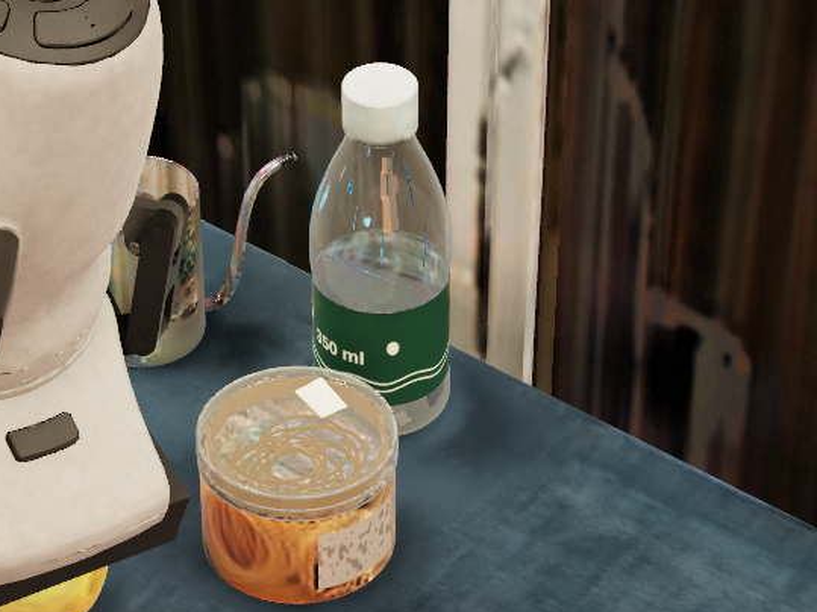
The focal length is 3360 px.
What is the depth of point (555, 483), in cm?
144.4
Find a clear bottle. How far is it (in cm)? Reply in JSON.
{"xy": [381, 197], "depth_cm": 139.0}
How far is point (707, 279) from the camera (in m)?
1.580
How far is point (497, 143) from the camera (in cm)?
155.1
